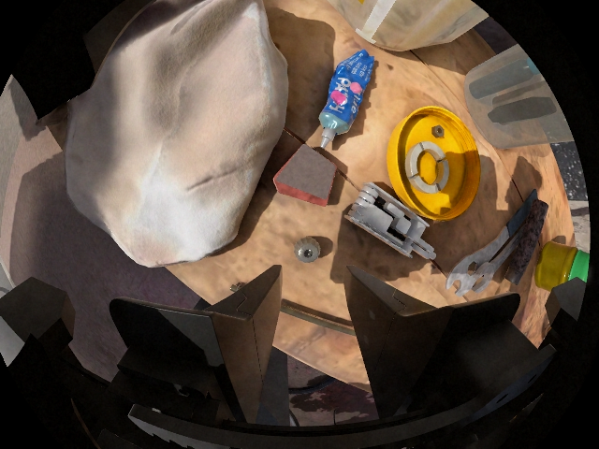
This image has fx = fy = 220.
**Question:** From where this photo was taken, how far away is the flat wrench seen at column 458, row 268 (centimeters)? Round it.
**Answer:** 17

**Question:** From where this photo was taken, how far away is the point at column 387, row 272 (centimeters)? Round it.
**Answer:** 17

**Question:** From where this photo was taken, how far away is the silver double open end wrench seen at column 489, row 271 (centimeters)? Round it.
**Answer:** 17

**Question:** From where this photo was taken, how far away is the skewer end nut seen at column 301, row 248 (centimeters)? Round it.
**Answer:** 15

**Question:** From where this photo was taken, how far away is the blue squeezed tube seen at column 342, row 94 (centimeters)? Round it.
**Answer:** 14

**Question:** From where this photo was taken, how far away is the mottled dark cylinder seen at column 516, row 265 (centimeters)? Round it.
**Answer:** 16

